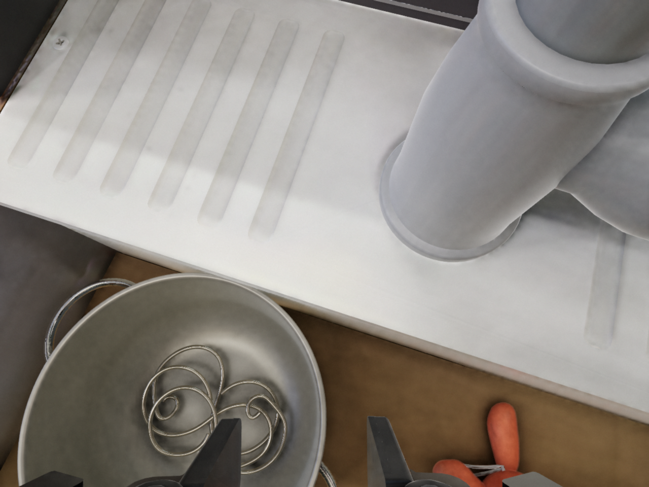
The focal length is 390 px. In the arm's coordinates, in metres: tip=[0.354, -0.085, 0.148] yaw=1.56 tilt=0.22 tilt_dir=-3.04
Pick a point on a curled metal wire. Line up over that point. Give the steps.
Curled metal wire: at (144, 409)
Going straight down, the gripper lands at: (315, 412)
Error right in the picture ≈ -0.089 m
Error up in the picture ≈ 0.000 m
Picture right, in the arm's axes = (cos(yaw), sin(yaw)) = (cos(1.56), sin(1.56)) = (0.011, 1.000)
Picture up, in the arm's axes = (-sin(yaw), cos(yaw)) = (-1.000, 0.011)
Move = error right · picture right + error up · picture up = -0.089 · (0.011, 1.000) + 0.000 · (-1.000, 0.011) = (-0.001, -0.089) m
New position = tip + move = (0.354, -0.085) + (-0.001, -0.089) = (0.353, -0.174) m
Distance to move = √((-0.001)² + (-0.089)²) = 0.089 m
Lined up already (within 0.02 m)? 0.089 ≥ 0.02, so no
